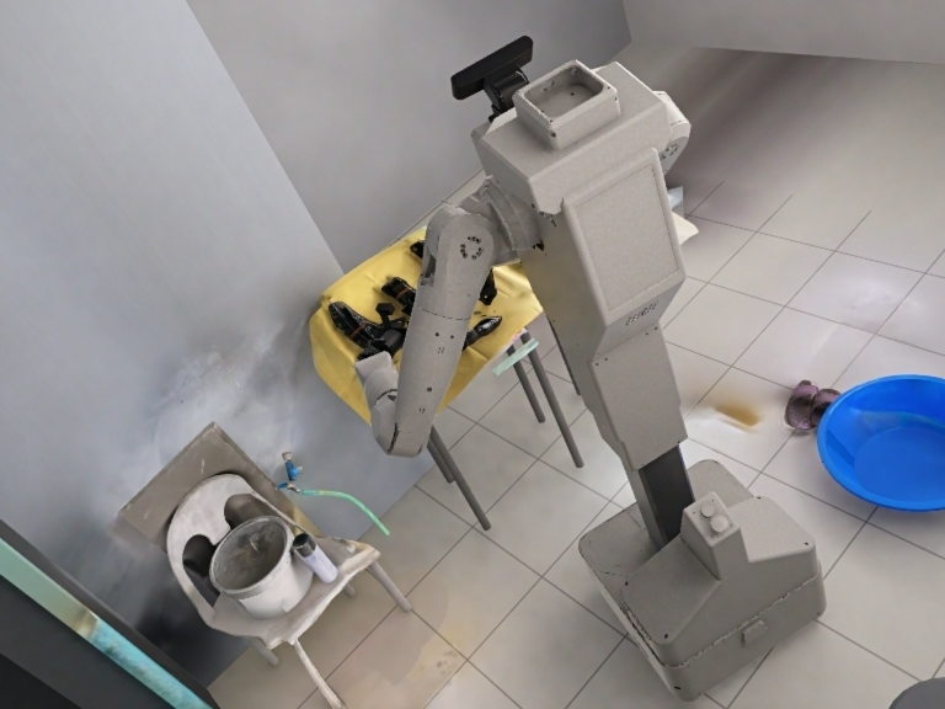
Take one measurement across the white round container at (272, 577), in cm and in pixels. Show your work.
Physical size ≈ 31.1 cm
Opposite edges: (228, 533), (297, 602)
Size in the image = √((297 − 228)² + (602 − 533)²) = 98 px
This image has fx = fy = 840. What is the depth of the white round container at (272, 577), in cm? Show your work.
Depth = focal length × physical size / size in the image = 840 × 31.1 / 98 = 266.6 cm
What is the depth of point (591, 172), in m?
1.338
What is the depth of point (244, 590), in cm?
243.5
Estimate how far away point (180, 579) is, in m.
2.546
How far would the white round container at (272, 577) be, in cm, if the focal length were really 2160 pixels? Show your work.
Depth = focal length × physical size / size in the image = 2160 × 31.1 / 98 = 685.5 cm
